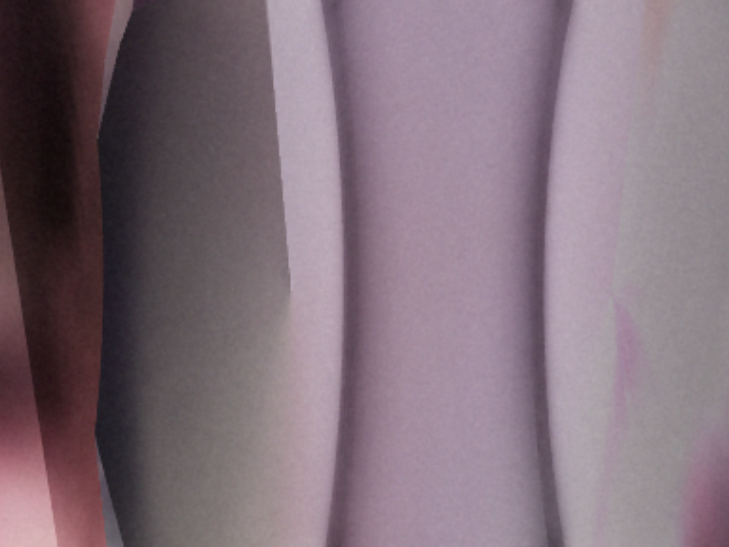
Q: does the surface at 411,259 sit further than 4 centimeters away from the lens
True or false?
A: true
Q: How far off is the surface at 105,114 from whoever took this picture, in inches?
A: 0.7
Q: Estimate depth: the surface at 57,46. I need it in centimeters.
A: 2.7
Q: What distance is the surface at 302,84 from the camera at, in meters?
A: 0.043
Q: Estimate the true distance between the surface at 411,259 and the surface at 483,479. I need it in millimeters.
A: 20
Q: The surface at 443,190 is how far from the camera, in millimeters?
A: 61
